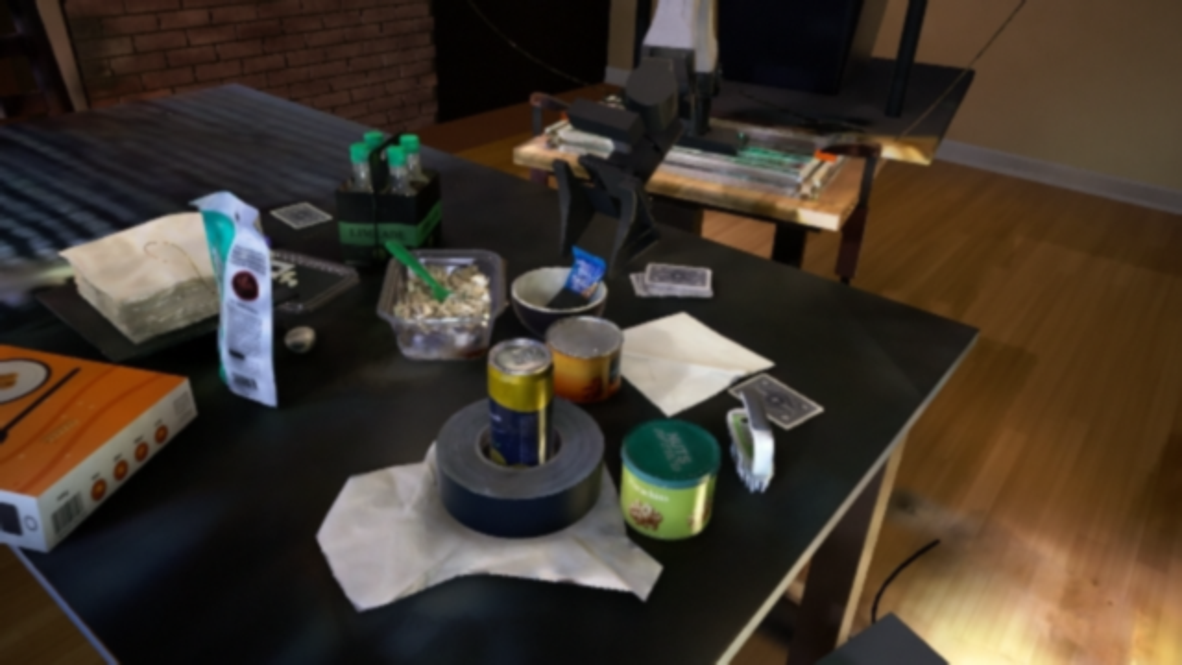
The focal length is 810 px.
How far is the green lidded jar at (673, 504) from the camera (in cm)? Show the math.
Physical span ~ 8.0 cm
Edge pixels: (620, 497), (710, 510)
Span in the image = sqrt((710 - 620)**2 + (510 - 497)**2) = 91 px
Distance from the camera = focal length * physical span / span in the image = 810 * 8.0 / 91 = 71.2 cm
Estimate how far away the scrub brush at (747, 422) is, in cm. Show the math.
Physical span ~ 9.8 cm
Edge pixels: (742, 389), (759, 485)
Span in the image = sqrt((759 - 742)**2 + (485 - 389)**2) = 97 px
Distance from the camera = focal length * physical span / span in the image = 810 * 9.8 / 97 = 81.8 cm
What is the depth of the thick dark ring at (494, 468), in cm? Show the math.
Physical span ~ 14.9 cm
Edge pixels: (435, 468), (603, 468)
Span in the image = 603 - 435 = 168 px
Distance from the camera = focal length * physical span / span in the image = 810 * 14.9 / 168 = 71.8 cm
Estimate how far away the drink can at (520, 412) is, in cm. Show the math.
Physical span ~ 11.5 cm
Edge pixels: (520, 338), (520, 468)
Span in the image = 468 - 338 = 130 px
Distance from the camera = focal length * physical span / span in the image = 810 * 11.5 / 130 = 71.7 cm
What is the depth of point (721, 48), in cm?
183.5
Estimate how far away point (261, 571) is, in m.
0.659
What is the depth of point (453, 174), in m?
1.484
